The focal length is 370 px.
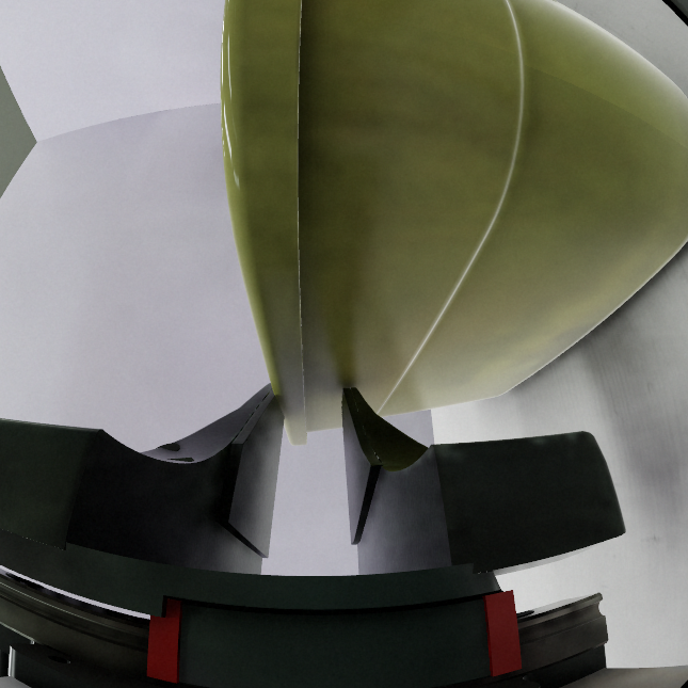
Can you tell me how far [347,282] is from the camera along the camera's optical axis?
81 mm

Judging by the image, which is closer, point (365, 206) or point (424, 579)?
point (424, 579)

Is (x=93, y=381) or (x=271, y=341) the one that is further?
(x=93, y=381)

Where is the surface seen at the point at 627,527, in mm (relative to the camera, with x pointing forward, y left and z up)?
(119, -133, -85)

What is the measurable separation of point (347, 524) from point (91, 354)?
41.7cm

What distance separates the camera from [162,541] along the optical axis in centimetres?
4.3

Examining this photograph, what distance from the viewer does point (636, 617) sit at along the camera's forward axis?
95 millimetres

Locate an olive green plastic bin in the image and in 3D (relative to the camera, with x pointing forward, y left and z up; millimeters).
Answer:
(390, 255), at (75, -10, 19)

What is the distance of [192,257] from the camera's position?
51.5 cm

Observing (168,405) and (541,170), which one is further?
(168,405)

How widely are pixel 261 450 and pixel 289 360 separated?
2.9 centimetres

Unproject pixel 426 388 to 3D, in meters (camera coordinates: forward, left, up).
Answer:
(0.180, -0.041, -0.022)

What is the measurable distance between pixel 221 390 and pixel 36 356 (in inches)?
12.79

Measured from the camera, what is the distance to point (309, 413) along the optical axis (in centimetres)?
17.6

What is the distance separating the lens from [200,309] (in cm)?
48.0

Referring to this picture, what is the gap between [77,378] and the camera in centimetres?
42.1

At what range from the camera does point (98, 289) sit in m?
0.480
